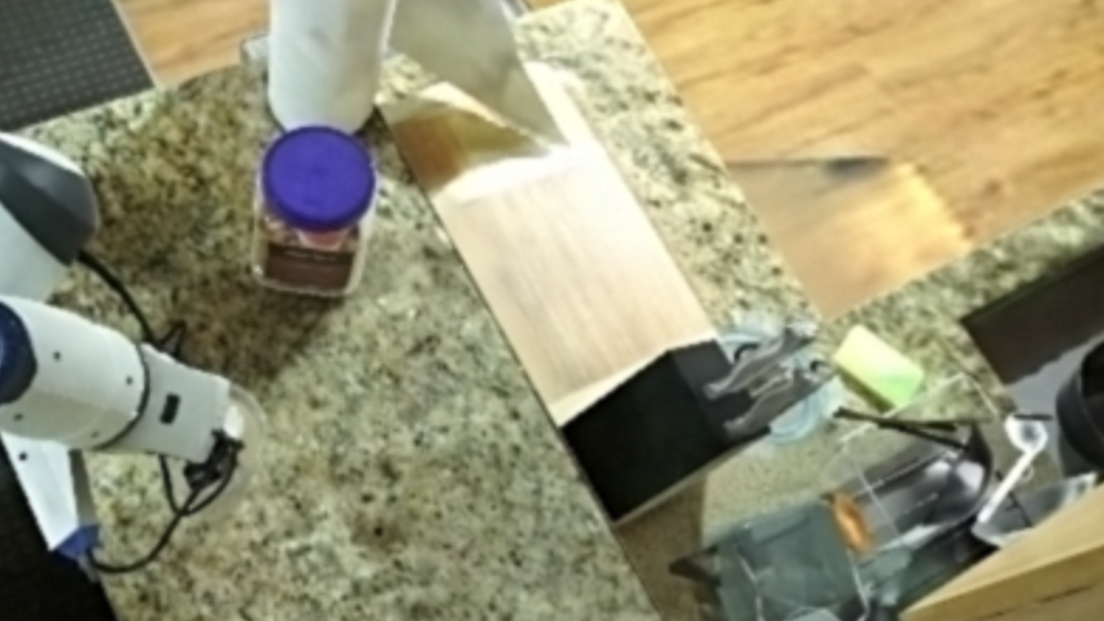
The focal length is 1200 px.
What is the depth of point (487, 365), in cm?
135.9
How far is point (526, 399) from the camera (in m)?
1.355
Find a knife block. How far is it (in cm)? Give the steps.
Pixel: (642, 467)
Endpoints: (667, 350), (733, 456)
Apparent size = √((733 - 667)² + (456 - 350)²) = 125 px
Actual size ≈ 13.9 cm
Distance = focal length · actual size / apparent size = 1200 · 13.9 / 125 = 133.4 cm
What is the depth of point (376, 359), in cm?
133.0
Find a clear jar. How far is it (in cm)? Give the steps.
Pixel: (331, 272)
Endpoints: (254, 231), (366, 250)
Apparent size = √((366 - 254)² + (250 - 231)²) = 114 px
Actual size ≈ 11.5 cm
Distance = focal length · actual size / apparent size = 1200 · 11.5 / 114 = 121.1 cm
